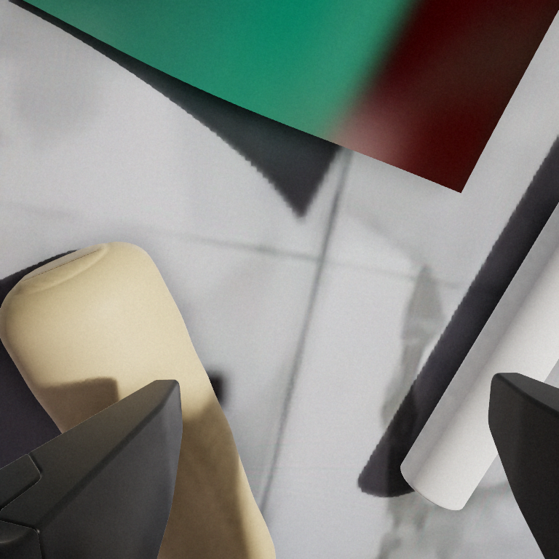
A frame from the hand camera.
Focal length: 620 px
I want to know how far pixel (111, 253) is from the camera. Use cm. Use a full sentence.
Pixel (111, 253) is at a depth of 12.7 centimetres.
Does the gap between the lens and pixel (33, 235) exceed 6.2 centimetres? Answer yes or no.
yes
Nearer to camera: pixel (437, 535), or pixel (132, 373)? Use a full sentence.
Out of pixel (437, 535) and pixel (132, 373), closest to the camera is pixel (132, 373).
